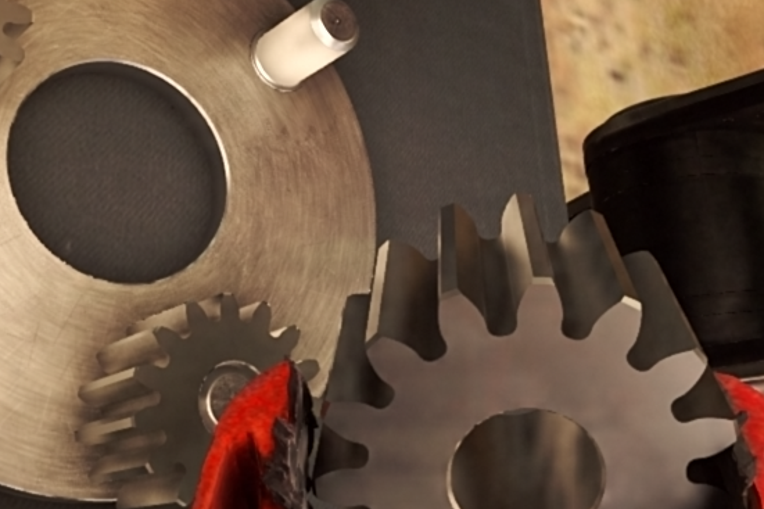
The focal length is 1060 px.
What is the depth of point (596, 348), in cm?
10.0
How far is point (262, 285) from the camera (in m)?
0.244
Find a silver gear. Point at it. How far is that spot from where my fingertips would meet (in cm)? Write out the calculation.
Where the fingertips would meet: at (513, 416), depth ≈ 11.7 cm
Silver gear: at (452, 329), depth ≈ 9.9 cm
Forward = object depth − fingertip depth = 9.9 − 11.7 = -1.8 cm
Right of the fingertips ≈ -0.7 cm
Down from the fingertips ≈ -1.3 cm
Distance = √(forward² + right² + down²) = √((-1.8)² + (-0.7)² + (-1.3)²) = 2.3 cm
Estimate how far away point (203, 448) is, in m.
0.195
